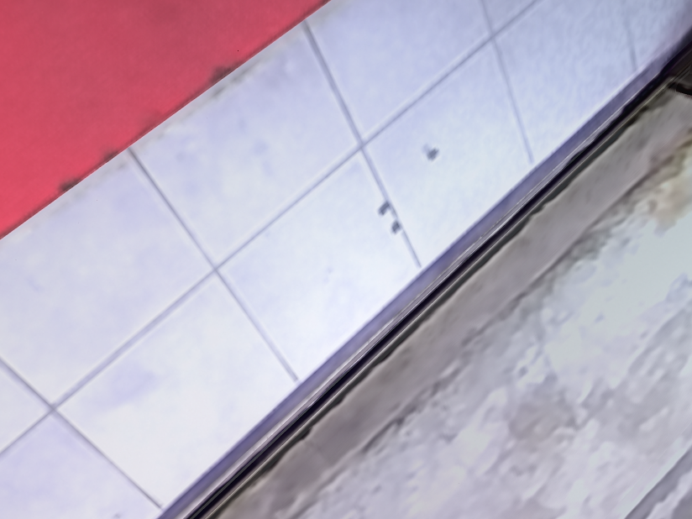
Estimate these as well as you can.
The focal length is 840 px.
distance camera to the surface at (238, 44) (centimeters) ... 72.8
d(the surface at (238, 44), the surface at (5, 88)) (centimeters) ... 21.0
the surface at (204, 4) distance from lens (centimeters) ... 67.3
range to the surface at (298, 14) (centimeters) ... 75.8
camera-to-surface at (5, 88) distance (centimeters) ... 59.3
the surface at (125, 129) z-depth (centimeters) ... 69.8
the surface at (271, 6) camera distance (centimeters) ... 72.7
